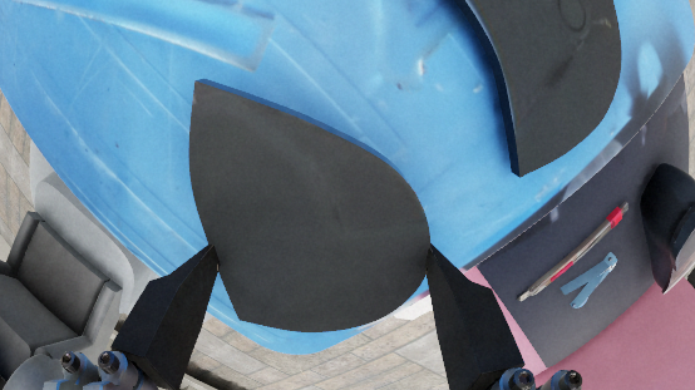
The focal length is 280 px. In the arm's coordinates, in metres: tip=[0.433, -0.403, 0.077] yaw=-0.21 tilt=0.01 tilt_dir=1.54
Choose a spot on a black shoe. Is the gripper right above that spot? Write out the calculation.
Black shoe: at (661, 225)
Spot straight below the gripper: (322, 216)
Error right in the picture ≈ 0.284 m
Error up in the picture ≈ -0.016 m
Picture right, in the arm's axes = (cos(yaw), sin(yaw)) = (cos(-0.21), sin(-0.21)) = (0.978, -0.208)
Picture up, in the arm's axes = (-sin(yaw), cos(yaw)) = (0.208, 0.978)
Move = error right * picture right + error up * picture up = 0.284 * (0.978, -0.208) + (-0.016) * (0.208, 0.978) = (0.274, -0.075) m
Target = tip + move = (0.433, -0.403) + (0.274, -0.075) = (0.707, -0.478) m
Length of the move = sqrt(0.274^2 + (-0.075)^2) = 0.284 m
Lined up (within 0.02 m)? 0.284 >= 0.02, so no
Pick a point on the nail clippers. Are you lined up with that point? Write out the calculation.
Nail clippers: at (587, 276)
Spot straight below the gripper: (322, 216)
Error right in the picture ≈ 0.251 m
Error up in the picture ≈ -0.096 m
Picture right, in the arm's axes = (cos(yaw), sin(yaw)) = (cos(-0.21), sin(-0.21)) = (0.978, -0.208)
Picture up, in the arm's axes = (-sin(yaw), cos(yaw)) = (0.208, 0.978)
Move = error right * picture right + error up * picture up = 0.251 * (0.978, -0.208) + (-0.096) * (0.208, 0.978) = (0.226, -0.146) m
Target = tip + move = (0.433, -0.403) + (0.226, -0.146) = (0.659, -0.549) m
Length of the move = sqrt(0.226^2 + (-0.146)^2) = 0.269 m
Lined up (within 0.02 m)? 0.269 >= 0.02, so no
